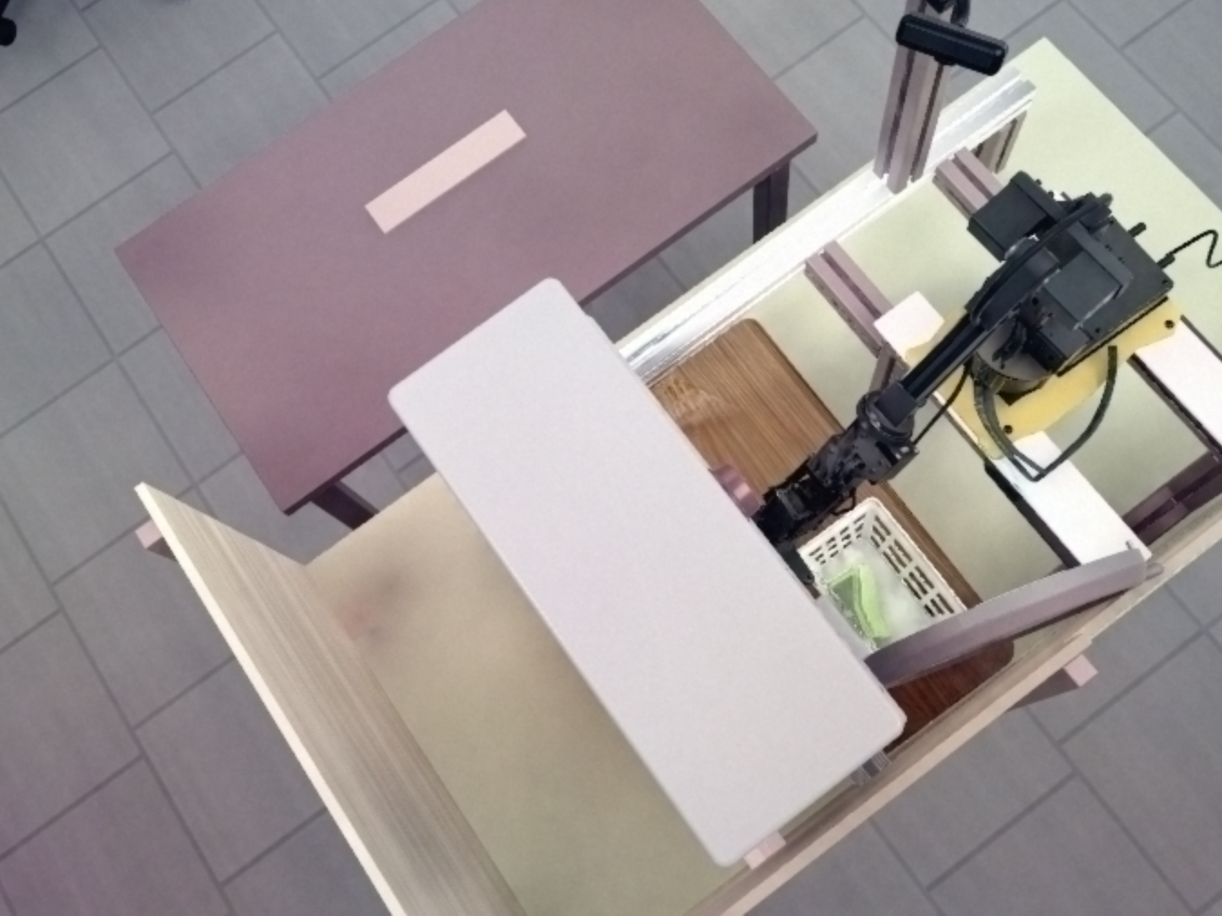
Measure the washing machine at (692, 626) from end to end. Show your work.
True size ≈ 37.5 cm
Edge pixels: (478, 326), (817, 800)
Size in pixels = √((817 − 478)² + (800 − 326)²) = 583 px
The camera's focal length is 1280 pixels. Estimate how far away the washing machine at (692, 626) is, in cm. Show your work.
Distance from the camera = focal length × true size ÷ size in pixels = 1280 × 37.5 ÷ 583 = 82.3 cm
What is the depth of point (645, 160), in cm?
158.2
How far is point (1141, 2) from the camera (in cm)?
239.7
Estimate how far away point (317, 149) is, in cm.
163.3
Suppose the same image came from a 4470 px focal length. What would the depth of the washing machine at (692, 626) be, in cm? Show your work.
Distance from the camera = focal length × true size ÷ size in pixels = 4470 × 37.5 ÷ 583 = 287.5 cm
